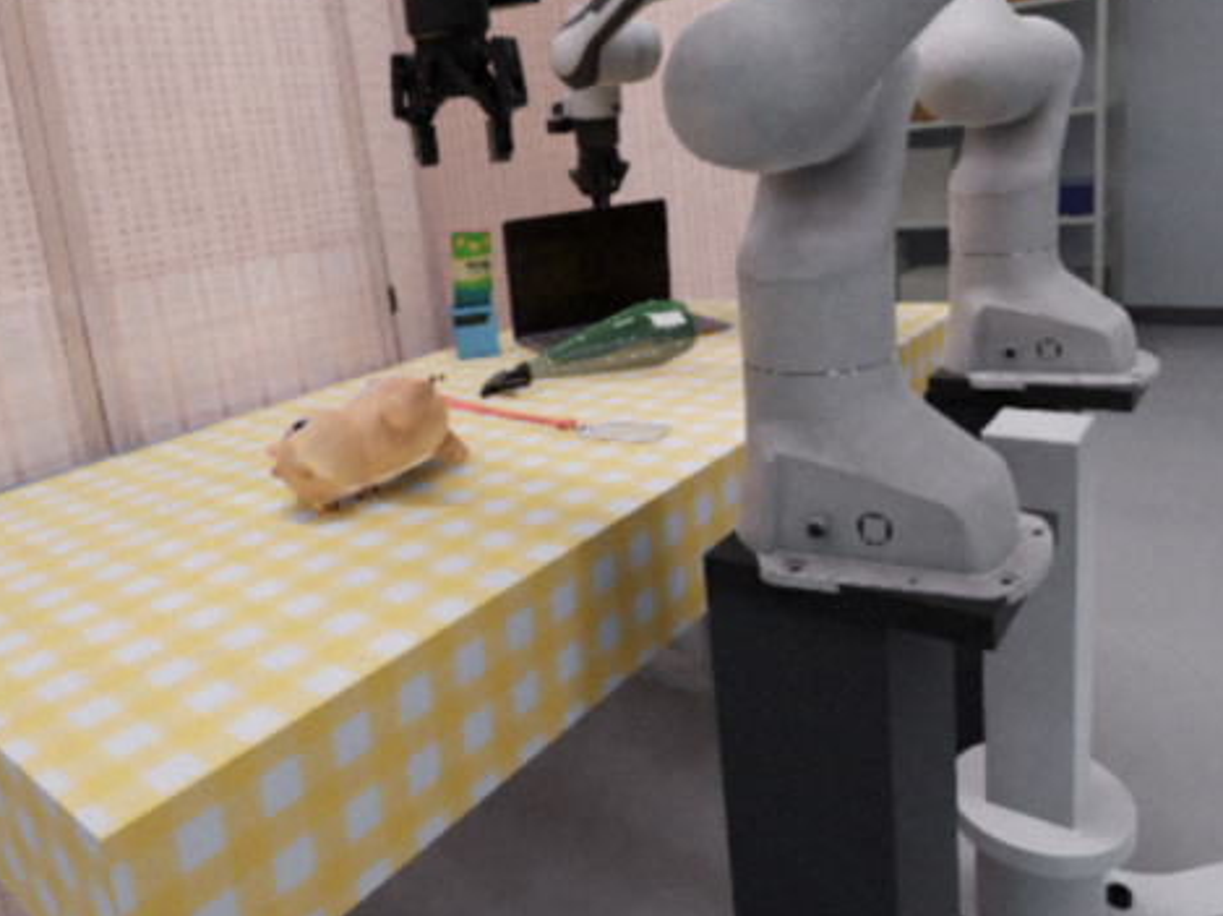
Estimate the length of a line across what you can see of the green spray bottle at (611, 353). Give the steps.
Actual span ≈ 19.9 cm
Opposite edges: (563, 378), (690, 314)
Span in the image = sqrt((690 - 563)^2 + (378 - 314)^2) = 142 px
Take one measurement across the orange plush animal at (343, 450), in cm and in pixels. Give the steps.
Actual span ≈ 18.0 cm
Opposite edges: (279, 477), (445, 409)
Span in the image = sqrt((445 - 279)^2 + (477 - 409)^2) = 179 px
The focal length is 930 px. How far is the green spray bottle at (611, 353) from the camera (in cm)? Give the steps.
Distance = focal length * actual span / span in the image = 930 * 19.9 / 142 = 130.3 cm
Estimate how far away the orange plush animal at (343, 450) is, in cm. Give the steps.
Distance = focal length * actual span / span in the image = 930 * 18.0 / 179 = 93.5 cm
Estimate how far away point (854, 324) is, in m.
0.626
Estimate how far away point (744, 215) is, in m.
2.332
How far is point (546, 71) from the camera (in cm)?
224.8
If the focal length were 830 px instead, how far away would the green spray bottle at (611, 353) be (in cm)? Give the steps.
Distance = focal length * actual span / span in the image = 830 * 19.9 / 142 = 116.3 cm
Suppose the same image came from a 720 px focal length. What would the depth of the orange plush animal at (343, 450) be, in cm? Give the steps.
Distance = focal length * actual span / span in the image = 720 * 18.0 / 179 = 72.4 cm
